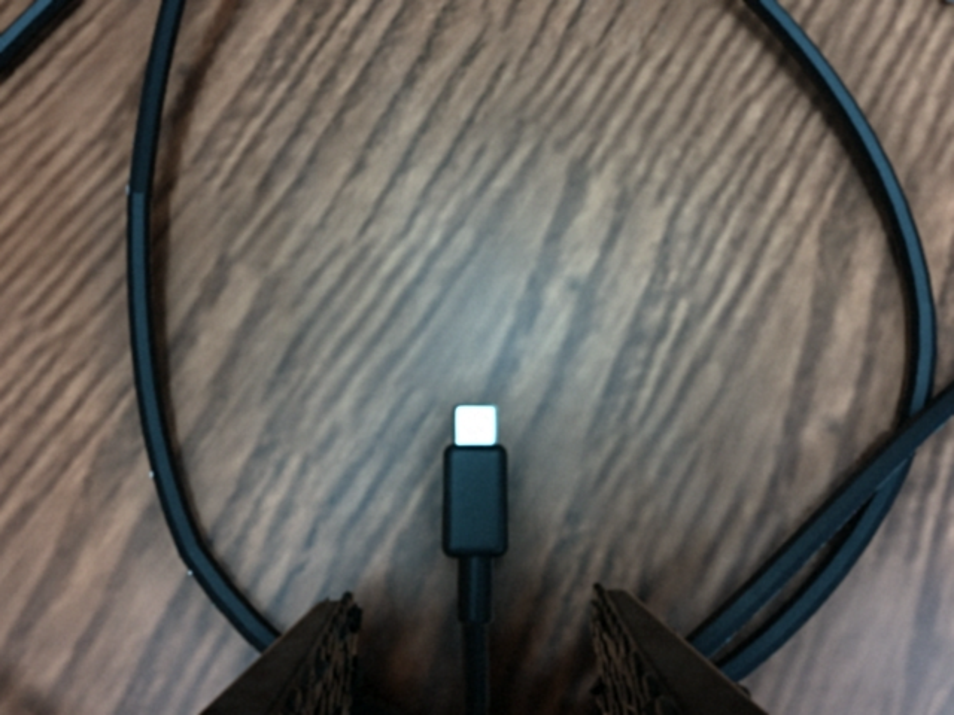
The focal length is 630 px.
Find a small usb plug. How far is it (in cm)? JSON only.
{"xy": [474, 487], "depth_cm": 10.4}
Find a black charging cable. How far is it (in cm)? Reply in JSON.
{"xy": [859, 495], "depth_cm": 10.2}
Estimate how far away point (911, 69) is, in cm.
13.7
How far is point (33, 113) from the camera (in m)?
0.13
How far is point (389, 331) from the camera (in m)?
0.12
